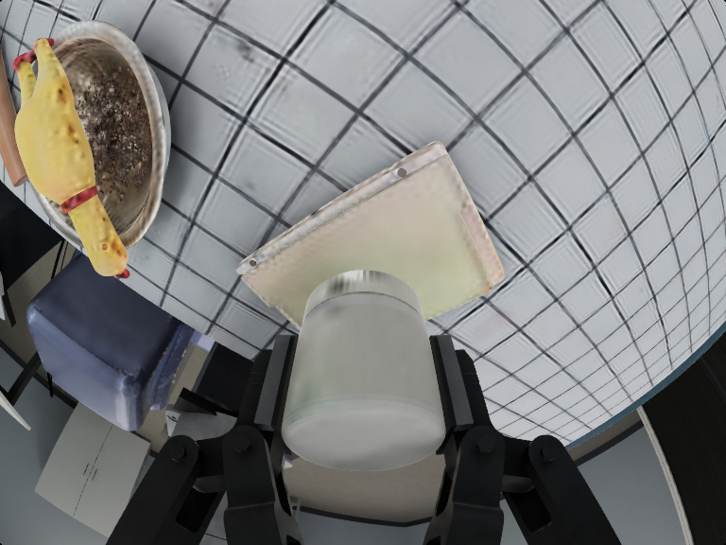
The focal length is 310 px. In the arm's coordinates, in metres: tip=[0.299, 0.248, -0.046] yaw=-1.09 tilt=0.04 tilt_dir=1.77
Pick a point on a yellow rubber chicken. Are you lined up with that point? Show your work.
Yellow rubber chicken: at (43, 125)
Where the gripper would land: (365, 323)
Offset right in the image ≈ -0.141 m
Offset up in the image ≈ 0.099 m
Image right, in the arm's axes = (cos(yaw), sin(yaw)) = (cos(-1.09), sin(-1.09)) = (0.462, -0.887)
Image up, in the arm's axes = (-sin(yaw), cos(yaw)) = (0.887, 0.462)
Move = offset right × image right + offset up × image up = -0.141 × (0.462, -0.887) + 0.099 × (0.887, 0.462) = (0.023, 0.171) m
New position = tip + move = (0.299, 0.248) + (0.023, 0.171) = (0.322, 0.419) m
Length of the move = √(0.023² + 0.171²) = 0.173 m
Lined up (within 0.02 m)? 0.173 ≥ 0.02, so no
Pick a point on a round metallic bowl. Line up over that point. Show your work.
Round metallic bowl: at (99, 58)
Where the gripper would land: (365, 323)
Offset right in the image ≈ -0.148 m
Offset up in the image ≈ 0.129 m
Image right, in the arm's axes = (cos(yaw), sin(yaw)) = (cos(-1.09), sin(-1.09)) = (0.462, -0.887)
Image up, in the arm's axes = (-sin(yaw), cos(yaw)) = (0.887, 0.462)
Move = offset right × image right + offset up × image up = -0.148 × (0.462, -0.887) + 0.129 × (0.887, 0.462) = (0.046, 0.191) m
New position = tip + move = (0.299, 0.248) + (0.046, 0.191) = (0.345, 0.439) m
Length of the move = √(0.046² + 0.191²) = 0.196 m
Lined up already (within 0.02 m)? 0.196 ≥ 0.02, so no
